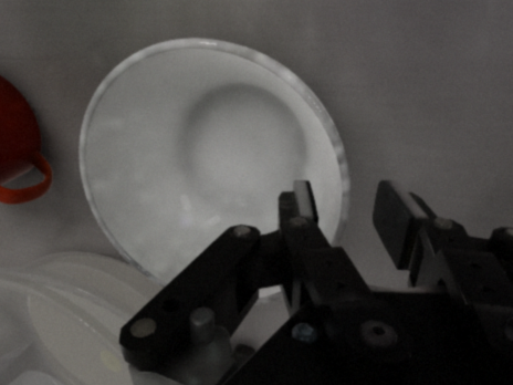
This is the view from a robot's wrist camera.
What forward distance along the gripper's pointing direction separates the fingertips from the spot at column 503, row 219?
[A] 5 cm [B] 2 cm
A
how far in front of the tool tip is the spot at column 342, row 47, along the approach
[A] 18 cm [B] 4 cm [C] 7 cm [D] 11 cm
C
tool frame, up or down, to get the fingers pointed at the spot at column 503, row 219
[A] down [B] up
A
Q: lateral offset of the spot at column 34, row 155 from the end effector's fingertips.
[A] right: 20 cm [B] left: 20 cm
B
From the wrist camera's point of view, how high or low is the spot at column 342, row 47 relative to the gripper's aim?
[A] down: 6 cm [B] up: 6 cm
B
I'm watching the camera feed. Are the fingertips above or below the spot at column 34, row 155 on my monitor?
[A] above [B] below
B
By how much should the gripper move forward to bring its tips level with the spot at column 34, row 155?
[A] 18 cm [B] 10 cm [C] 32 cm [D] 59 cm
B
